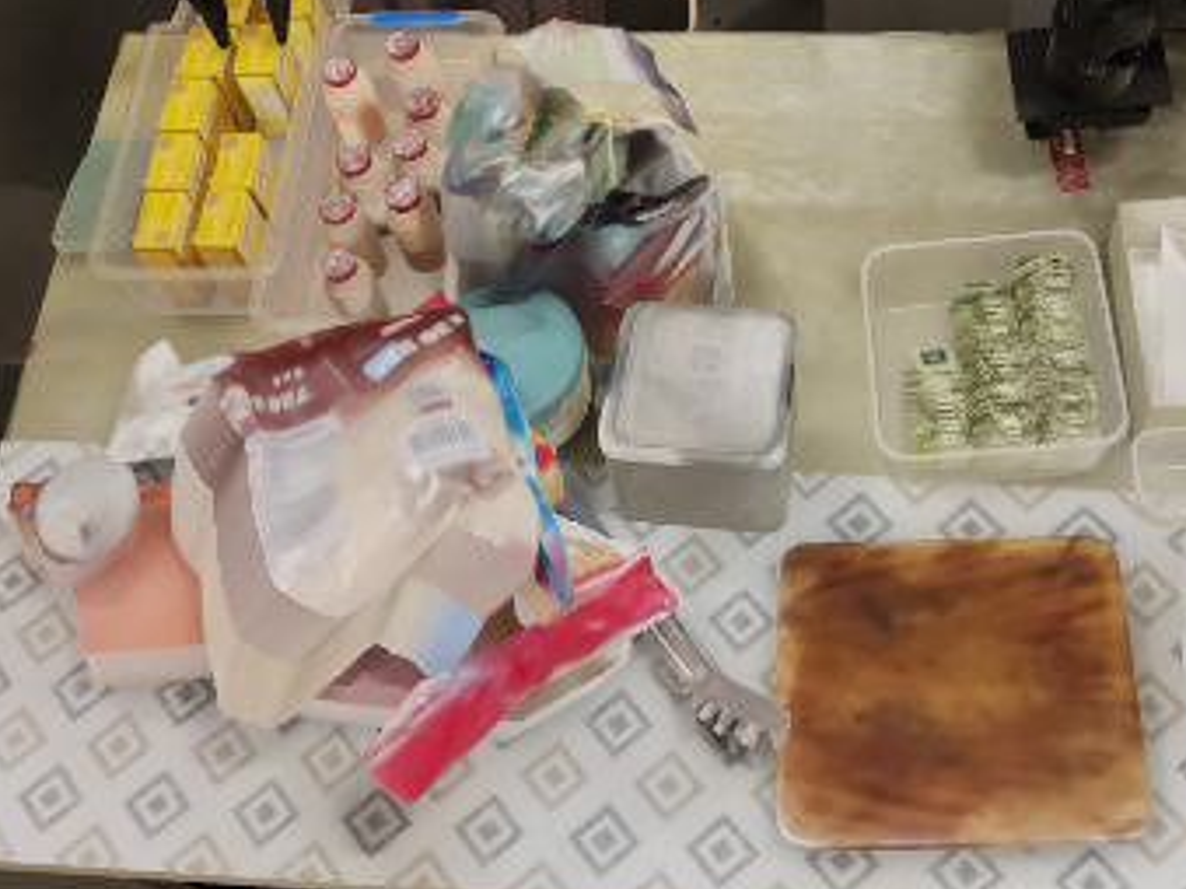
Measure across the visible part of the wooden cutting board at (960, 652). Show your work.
Physical span ~ 19.4 cm
Opposite edges: (958, 539), (966, 850)
Span in pixels = sqrt((966 - 958)**2 + (850 - 539)**2) = 311 px
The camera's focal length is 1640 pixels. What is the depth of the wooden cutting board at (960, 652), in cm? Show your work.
Depth = focal length * physical span / span in pixels = 1640 * 19.4 / 311 = 102.3 cm
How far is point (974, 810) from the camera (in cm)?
96.9
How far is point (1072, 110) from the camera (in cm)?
109.6
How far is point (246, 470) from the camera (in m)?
0.938
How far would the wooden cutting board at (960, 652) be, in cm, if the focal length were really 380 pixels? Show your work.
Depth = focal length * physical span / span in pixels = 380 * 19.4 / 311 = 23.7 cm
